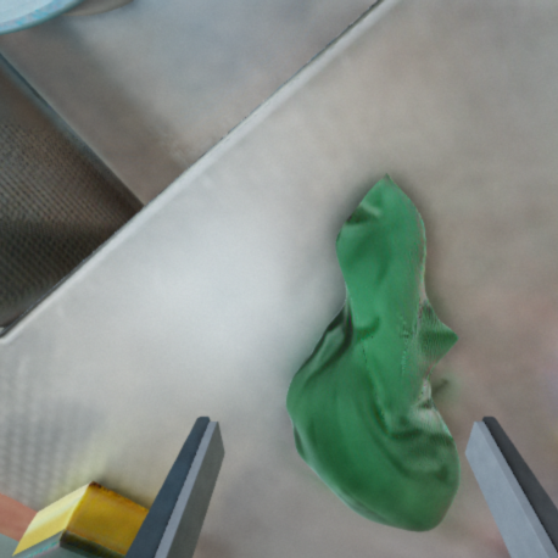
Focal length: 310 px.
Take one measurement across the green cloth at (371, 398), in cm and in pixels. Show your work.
Actual size ~ 15.5 cm
Opposite edges: (370, 189), (373, 521)
Size in pixels = sqrt((373 - 370)**2 + (521 - 189)**2) = 332 px
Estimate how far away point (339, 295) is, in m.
0.16
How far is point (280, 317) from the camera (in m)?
0.17
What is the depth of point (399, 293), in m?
0.12
